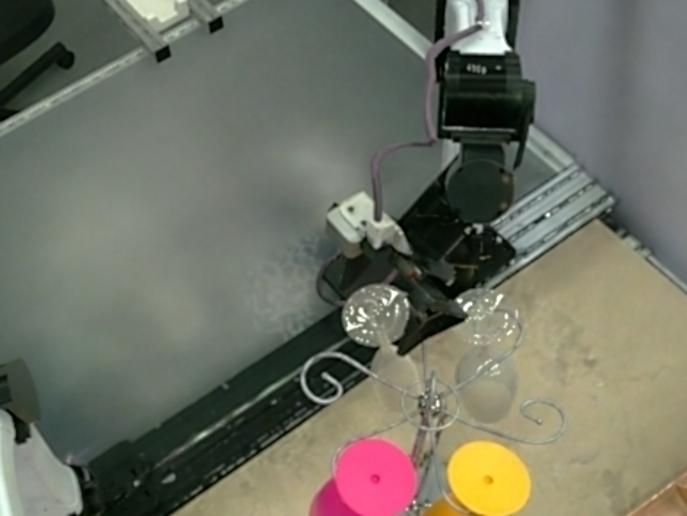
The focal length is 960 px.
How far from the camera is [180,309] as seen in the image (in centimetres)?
138.9

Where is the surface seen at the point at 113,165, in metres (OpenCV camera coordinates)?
(-0.375, -0.149, 1.543)

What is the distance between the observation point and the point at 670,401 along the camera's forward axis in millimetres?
1297

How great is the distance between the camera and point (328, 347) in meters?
1.351

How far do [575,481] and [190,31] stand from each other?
3.313ft

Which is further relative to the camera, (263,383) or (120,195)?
(120,195)

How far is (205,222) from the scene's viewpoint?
4.836 feet

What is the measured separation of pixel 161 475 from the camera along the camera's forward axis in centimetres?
125.1

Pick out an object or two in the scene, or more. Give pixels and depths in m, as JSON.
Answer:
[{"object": "pink wine glass", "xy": [364, 472], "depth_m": 0.893}, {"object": "silver wine glass rack", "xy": [430, 486], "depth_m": 1.215}, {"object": "yellow wine glass", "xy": [488, 474], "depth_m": 0.888}]

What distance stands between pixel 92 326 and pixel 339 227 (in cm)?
65.4

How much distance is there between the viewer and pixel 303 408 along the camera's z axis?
4.266ft

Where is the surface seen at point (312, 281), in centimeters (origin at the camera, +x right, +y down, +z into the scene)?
(-4.8, 3.5, 141.0)

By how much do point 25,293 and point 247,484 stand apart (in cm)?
45.9

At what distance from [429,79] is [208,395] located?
2.110 ft

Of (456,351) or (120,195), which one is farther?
(120,195)

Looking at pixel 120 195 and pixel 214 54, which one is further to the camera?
pixel 214 54

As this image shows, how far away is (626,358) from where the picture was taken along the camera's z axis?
1333 mm

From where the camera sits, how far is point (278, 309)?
138.5 centimetres
